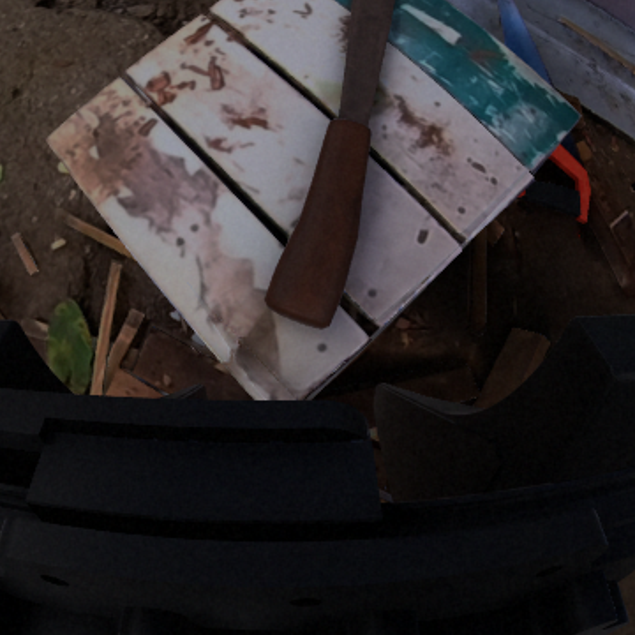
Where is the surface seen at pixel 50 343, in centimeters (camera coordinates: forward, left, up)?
(58.9, 36.6, -4.0)

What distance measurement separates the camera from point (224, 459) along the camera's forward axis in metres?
0.038

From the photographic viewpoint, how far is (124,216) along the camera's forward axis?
0.318 m

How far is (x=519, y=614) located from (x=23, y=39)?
3.157 ft

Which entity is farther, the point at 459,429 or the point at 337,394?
the point at 337,394

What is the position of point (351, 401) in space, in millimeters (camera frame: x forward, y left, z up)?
(590, -43, -104)

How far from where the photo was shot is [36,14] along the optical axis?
0.652 metres

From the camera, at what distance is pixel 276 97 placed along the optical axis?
0.329m

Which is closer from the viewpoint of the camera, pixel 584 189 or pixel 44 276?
pixel 44 276

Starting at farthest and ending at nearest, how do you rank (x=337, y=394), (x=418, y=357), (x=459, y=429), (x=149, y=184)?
(x=418, y=357)
(x=337, y=394)
(x=149, y=184)
(x=459, y=429)

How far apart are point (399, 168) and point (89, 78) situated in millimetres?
604

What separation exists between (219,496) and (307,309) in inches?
9.67

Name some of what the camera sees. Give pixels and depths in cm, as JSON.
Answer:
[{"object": "machete", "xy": [318, 297], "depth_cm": 28.1}]

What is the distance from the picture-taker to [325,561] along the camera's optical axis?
0.030m

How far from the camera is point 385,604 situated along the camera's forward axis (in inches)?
1.32

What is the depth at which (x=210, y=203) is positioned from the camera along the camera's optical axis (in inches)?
12.55

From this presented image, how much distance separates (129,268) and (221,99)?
1.201 ft

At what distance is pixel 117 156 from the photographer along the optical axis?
1.062 ft
